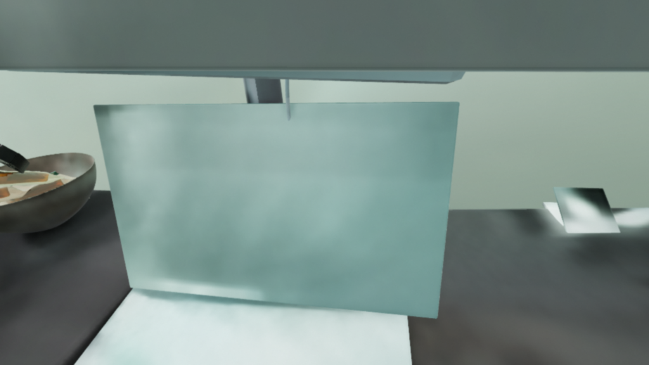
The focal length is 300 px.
the spot at 303,120 observed depth: 320 mm.
the wrapped bread pack @ 14,178 observed depth: 645 mm.
the spot at 442,149 observed depth: 304 mm.
the spot at 19,208 observed depth: 635 mm.
the spot at 52,352 observed depth: 476 mm.
the spot at 96,207 observed depth: 851 mm.
